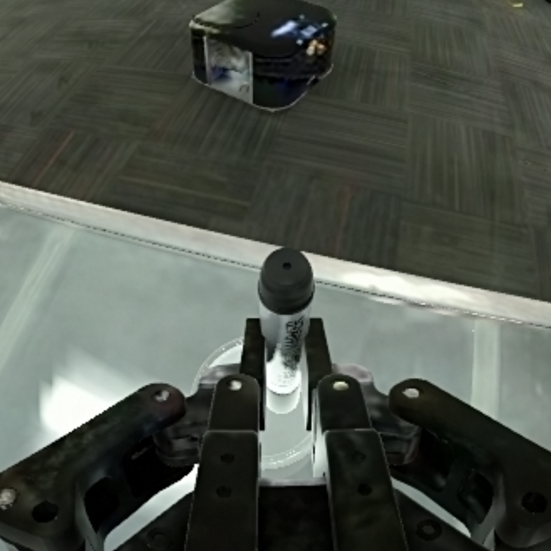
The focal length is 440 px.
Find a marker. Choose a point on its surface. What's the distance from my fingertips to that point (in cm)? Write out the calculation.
Where the fingertips would meet: at (283, 343), depth ≈ 15.6 cm
Marker: at (275, 283), depth ≈ 10.9 cm
Forward = object depth − fingertip depth = 10.9 − 15.6 = -4.7 cm
Right of the fingertips ≈ -0.3 cm
Down from the fingertips ≈ -2.9 cm
Straight-line distance = √(forward² + right² + down²) = √((-4.7)² + (-0.3)² + (-2.9)²) = 5.5 cm
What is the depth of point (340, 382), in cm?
11.0
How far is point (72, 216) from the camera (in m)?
0.403
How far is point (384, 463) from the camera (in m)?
0.077
